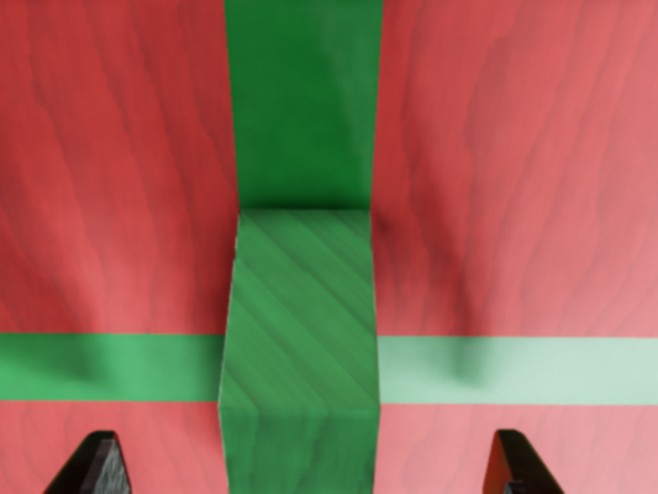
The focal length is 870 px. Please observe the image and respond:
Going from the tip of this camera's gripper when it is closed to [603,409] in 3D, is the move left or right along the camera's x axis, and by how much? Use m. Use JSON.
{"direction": "right", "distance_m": 0.040}

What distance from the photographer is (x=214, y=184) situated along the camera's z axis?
91 millimetres

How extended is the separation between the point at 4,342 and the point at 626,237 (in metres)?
0.076

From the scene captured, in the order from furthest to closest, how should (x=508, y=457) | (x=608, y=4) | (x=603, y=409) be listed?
1. (x=603, y=409)
2. (x=508, y=457)
3. (x=608, y=4)

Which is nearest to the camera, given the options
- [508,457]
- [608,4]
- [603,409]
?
[608,4]

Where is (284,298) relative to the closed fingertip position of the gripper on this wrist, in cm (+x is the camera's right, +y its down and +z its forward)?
(-0.2, -2.1, -2.4)

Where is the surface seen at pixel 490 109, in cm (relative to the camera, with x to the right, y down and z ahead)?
(1.6, -1.3, 8.4)

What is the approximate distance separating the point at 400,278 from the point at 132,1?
0.142 ft

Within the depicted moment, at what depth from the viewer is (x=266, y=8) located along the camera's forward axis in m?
0.077

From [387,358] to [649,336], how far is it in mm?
33

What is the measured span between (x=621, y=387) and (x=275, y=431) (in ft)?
0.190

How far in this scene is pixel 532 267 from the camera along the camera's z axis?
0.099 metres

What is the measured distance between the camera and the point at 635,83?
0.082 metres

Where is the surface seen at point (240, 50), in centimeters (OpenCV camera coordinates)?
(-0.8, -1.8, 7.9)

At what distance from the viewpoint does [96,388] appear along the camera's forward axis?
0.115 metres

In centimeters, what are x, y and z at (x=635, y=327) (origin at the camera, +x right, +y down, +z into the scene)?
(3.8, 1.0, 10.7)

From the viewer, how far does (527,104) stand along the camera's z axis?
8.4 cm

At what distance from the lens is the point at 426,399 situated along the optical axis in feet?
0.383

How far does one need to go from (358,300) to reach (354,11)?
27 mm

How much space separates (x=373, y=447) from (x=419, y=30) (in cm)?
3.8

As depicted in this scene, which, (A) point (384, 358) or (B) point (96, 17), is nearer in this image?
(B) point (96, 17)

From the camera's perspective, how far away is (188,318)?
10.5 cm

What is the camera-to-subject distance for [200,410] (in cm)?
11.8

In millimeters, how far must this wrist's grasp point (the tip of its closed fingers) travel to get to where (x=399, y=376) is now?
16

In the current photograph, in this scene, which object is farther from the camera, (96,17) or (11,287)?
(11,287)

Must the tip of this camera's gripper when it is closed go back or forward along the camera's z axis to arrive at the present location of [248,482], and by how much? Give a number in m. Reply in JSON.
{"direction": "back", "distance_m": 0.025}
